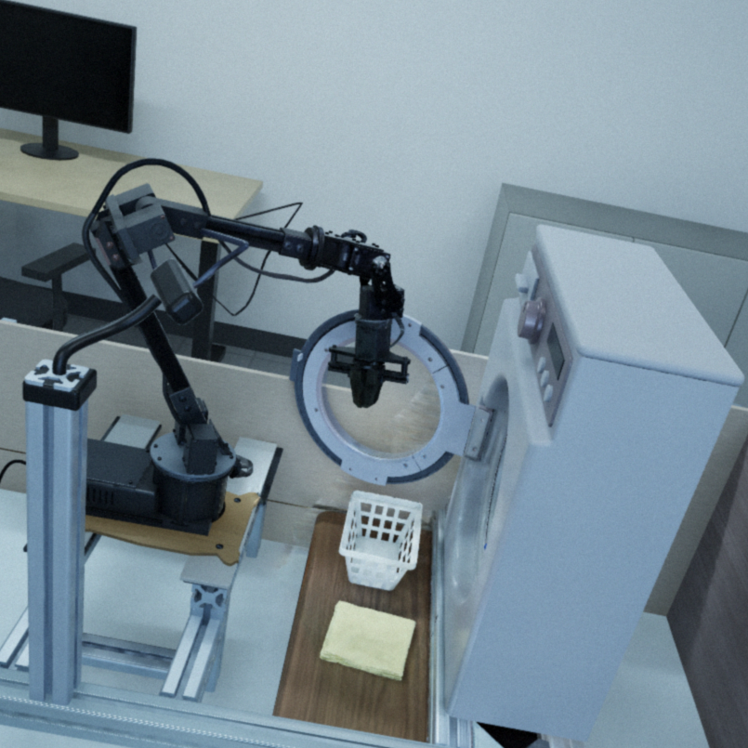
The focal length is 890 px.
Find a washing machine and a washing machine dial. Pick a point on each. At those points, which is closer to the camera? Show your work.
Washing machine: pixel (593, 398), depth ~ 75.9 cm
Washing machine dial: pixel (528, 314), depth ~ 90.8 cm
Compare the depths: 75.9 < 90.8
Closer to the camera: washing machine
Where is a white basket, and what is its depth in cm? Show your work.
Position in the image: (370, 558)
Opposite edges: (342, 534), (417, 549)
Apparent size = sqrt((417 - 342)**2 + (549 - 534)**2) = 76 px
Actual size ~ 10.3 cm
Depth = focal length * actual size / apparent size = 890 * 10.3 / 76 = 120.6 cm
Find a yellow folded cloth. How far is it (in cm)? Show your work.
Position in the image: (371, 643)
Opposite edges: (328, 629), (407, 651)
Apparent size = sqrt((407 - 328)**2 + (651 - 629)**2) = 82 px
Actual size ~ 10.1 cm
Depth = focal length * actual size / apparent size = 890 * 10.1 / 82 = 109.6 cm
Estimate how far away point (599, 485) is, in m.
0.801
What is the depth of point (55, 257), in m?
2.444
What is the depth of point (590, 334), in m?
0.761
